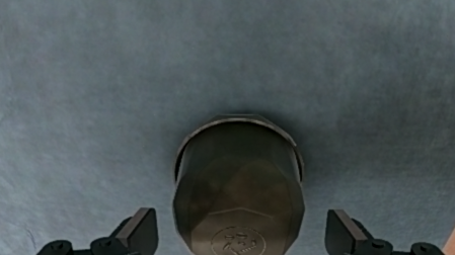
the spot at (95, 8) lateral offset from the jaws (metres):
left by 0.085
horizontal and vertical TCP correction for the spot at (279, 31) (metres):
right by 0.021 and up by 0.100
the spot at (122, 23) sideways correction (metres):
left by 0.068
Aim at the spot at (95, 8) image vertical direction:
up
Wrist camera up/down from the tool axis toward the spot at (122, 23):
up
camera range to the spot at (279, 31) (metres):
0.159
